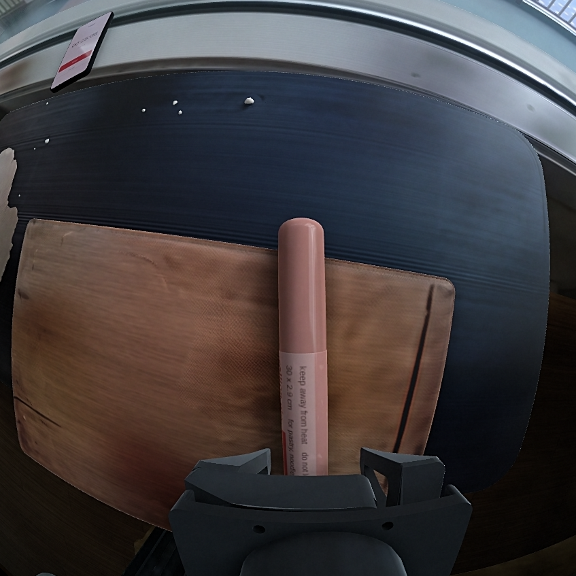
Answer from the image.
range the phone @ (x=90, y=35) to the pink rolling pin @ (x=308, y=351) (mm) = 523
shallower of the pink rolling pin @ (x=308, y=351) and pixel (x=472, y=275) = pink rolling pin @ (x=308, y=351)
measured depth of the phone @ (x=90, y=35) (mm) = 248
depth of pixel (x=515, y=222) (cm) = 20.8
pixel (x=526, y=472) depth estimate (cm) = 79.9
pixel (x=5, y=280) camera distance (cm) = 23.7
